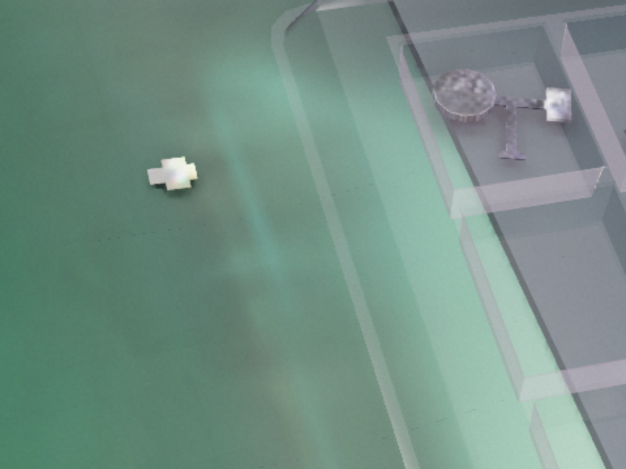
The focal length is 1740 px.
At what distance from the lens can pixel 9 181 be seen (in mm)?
336

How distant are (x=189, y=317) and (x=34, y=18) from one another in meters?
0.082

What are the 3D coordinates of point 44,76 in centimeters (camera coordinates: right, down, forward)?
(-5.4, -3.2, 35.3)

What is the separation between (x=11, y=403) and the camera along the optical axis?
1.005ft

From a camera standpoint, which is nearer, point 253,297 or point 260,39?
point 253,297

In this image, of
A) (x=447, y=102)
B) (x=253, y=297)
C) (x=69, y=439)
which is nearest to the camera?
(x=69, y=439)

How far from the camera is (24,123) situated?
345 mm

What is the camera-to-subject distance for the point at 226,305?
322mm

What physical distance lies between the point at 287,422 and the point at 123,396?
0.029 meters

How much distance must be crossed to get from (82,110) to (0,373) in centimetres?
6.3

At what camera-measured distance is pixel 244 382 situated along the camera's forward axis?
0.312m

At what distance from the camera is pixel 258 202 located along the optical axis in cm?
33.7

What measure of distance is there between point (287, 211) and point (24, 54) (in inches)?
2.62

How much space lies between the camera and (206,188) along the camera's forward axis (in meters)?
0.338

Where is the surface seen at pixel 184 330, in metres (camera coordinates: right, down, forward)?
(-0.023, 0.017, 0.318)

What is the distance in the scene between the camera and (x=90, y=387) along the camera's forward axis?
30.9 centimetres
